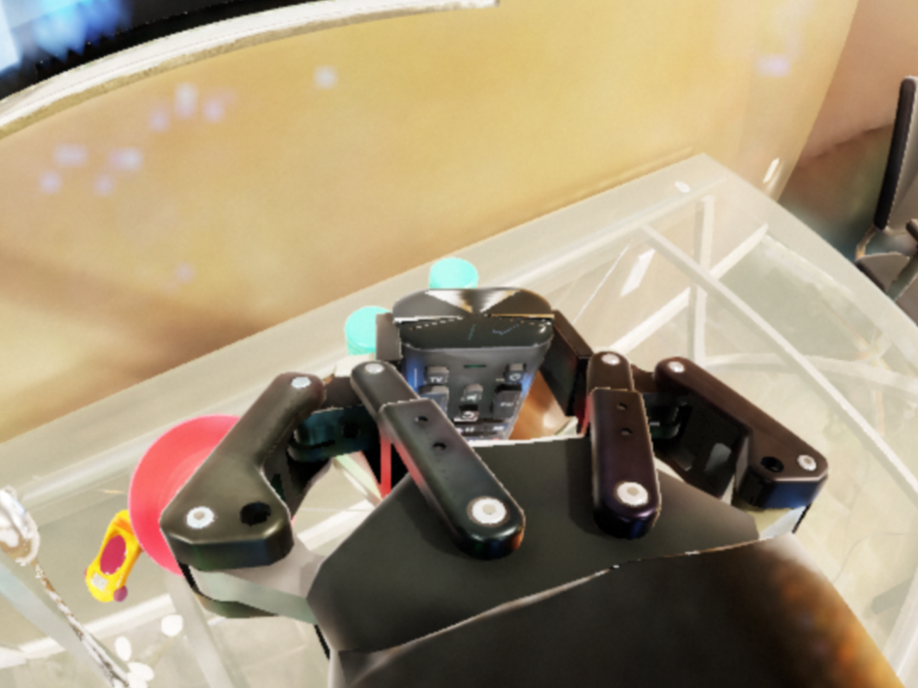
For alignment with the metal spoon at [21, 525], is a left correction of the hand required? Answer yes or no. Yes.
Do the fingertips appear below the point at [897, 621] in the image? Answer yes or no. No.
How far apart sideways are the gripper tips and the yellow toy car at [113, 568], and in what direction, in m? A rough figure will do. Left: 0.22 m.
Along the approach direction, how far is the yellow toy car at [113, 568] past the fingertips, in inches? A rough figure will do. 1 in.
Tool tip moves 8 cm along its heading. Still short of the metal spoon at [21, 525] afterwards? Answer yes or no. No.
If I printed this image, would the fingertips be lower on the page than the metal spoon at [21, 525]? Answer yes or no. No.
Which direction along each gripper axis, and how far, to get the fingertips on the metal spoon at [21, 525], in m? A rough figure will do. Left: 0.33 m, down: 0.20 m and forward: 0.04 m.
